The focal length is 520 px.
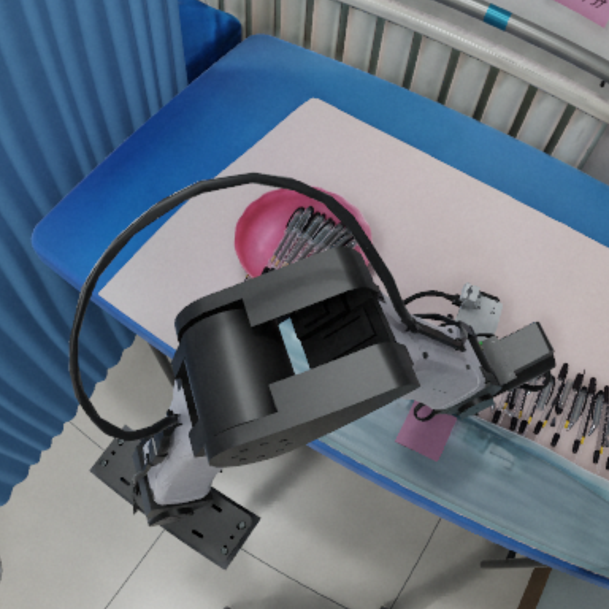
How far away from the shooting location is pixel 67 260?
772 millimetres

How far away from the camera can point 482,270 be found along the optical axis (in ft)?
2.617

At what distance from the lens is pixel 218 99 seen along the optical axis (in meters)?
0.960

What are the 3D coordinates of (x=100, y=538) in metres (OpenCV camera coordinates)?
(-0.536, 0.640, 1.235)

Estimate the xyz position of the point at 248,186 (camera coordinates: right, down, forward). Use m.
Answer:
(-0.095, -0.197, 0.856)

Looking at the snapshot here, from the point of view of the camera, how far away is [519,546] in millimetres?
607

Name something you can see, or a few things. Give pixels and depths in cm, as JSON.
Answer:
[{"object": "light blue sheet", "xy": [481, 482], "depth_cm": 60.3}, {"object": "white radiator", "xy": [513, 65], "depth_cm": 84.7}]

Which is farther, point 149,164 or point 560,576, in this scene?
point 560,576

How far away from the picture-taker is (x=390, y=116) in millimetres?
957

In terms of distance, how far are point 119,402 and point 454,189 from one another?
1075 millimetres

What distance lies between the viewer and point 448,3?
0.816m

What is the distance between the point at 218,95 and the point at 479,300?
0.663 m

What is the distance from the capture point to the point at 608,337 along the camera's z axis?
0.746 metres

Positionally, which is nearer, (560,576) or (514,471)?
(514,471)

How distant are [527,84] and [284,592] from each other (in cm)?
129.2

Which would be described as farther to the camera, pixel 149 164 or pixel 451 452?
pixel 149 164

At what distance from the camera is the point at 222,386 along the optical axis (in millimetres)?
278

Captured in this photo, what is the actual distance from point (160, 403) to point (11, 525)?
1.891ft
